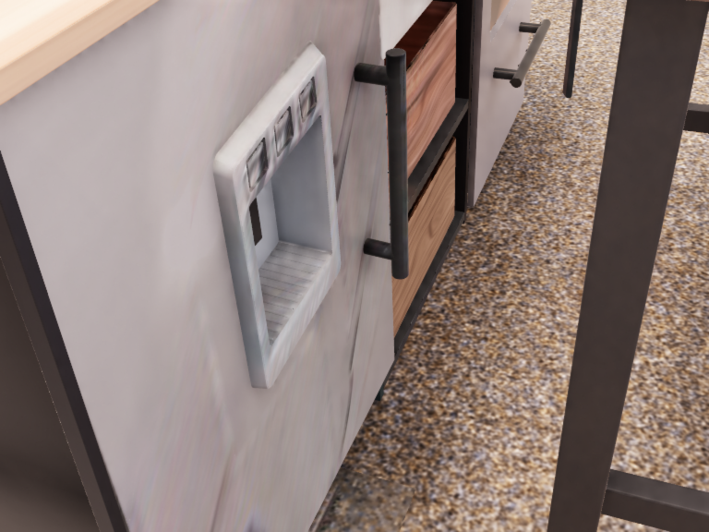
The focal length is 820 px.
**Please tell me the depth of the point at (561,96) as seen from the camera. Answer in mm. Use a full sentence.**
The range from the camera to the point at (561,96) is 1373 mm.

**Give an estimate of the distance between the point at (701,33) and the point at (160,11). Answer in mm. Use a full sentence.**
The distance from the point at (701,33) to the point at (160,11) is 243 mm.

**How far is the point at (367,346) from me, looking through this camera? Answer in mm. Use a full sentence.**
The point at (367,346) is at a depth of 743 mm.

**How far is the point at (150,175) to the point at (678,473)? Answer in mm. Use a full sentence.**
The Euclidean distance from the point at (150,175) to the point at (678,473) measures 595 mm.

**I'm trying to tell which is farther from the camera, the point at (678,473) or the point at (150,175). Use a full sentence.**
As for the point at (678,473) and the point at (150,175), the farther away is the point at (678,473).

**How far away from the viewer does the point at (530,155) sit? Answer in mm. Use a full sentence.**
The estimated depth of the point at (530,155) from the camera is 1228 mm.

**What's the distance to the point at (701,33) from the camera position? Answer in mm. Use a full sentence.**
The distance between the lens and the point at (701,33) is 365 mm.

**What's the depth to the point at (160,11)? Answer in mm. Use a full sentence.**
The point at (160,11) is at a depth of 374 mm.

